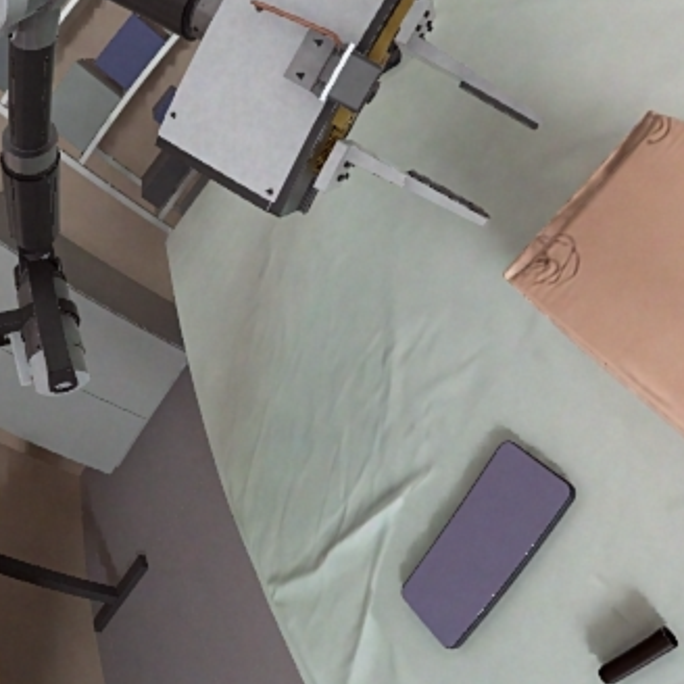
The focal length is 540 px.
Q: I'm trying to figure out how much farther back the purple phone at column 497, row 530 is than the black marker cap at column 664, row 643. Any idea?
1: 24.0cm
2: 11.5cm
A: 2: 11.5cm
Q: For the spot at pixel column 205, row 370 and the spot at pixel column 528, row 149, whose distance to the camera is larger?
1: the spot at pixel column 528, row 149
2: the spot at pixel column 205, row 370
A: 2: the spot at pixel column 205, row 370
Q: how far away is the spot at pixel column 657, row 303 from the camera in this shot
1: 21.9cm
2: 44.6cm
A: 1: 21.9cm
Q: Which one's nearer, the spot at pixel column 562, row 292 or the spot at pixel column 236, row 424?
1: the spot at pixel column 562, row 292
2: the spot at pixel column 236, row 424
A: 1: the spot at pixel column 562, row 292
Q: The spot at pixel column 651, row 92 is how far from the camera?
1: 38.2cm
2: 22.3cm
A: 1: 38.2cm
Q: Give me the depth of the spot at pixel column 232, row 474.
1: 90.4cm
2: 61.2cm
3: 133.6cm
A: 2: 61.2cm
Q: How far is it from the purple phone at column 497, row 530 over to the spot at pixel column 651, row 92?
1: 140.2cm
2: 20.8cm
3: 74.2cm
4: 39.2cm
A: 4: 39.2cm
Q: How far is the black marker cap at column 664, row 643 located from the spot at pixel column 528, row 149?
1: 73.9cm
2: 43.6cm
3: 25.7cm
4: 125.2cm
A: 2: 43.6cm
